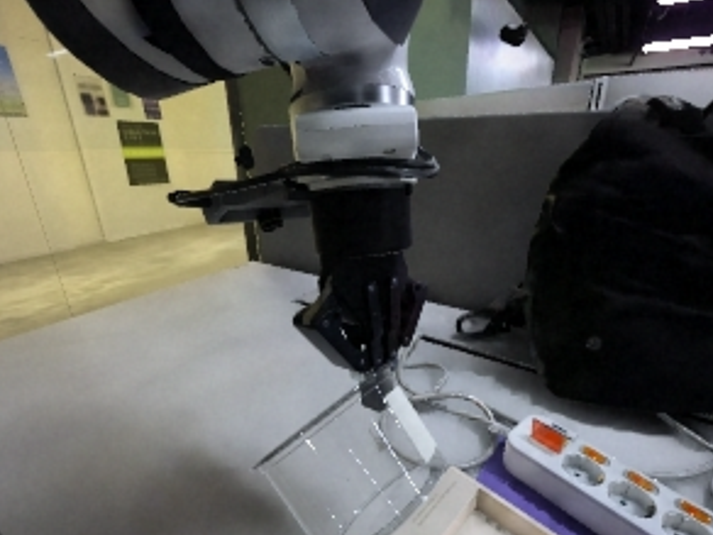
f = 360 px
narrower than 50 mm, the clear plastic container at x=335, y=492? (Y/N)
N

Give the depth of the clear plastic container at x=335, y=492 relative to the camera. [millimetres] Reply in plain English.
The camera is 199 mm from the clear plastic container at x=335, y=492.

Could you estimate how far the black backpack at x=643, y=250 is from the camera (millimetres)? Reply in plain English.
Somewhere near 458 mm.

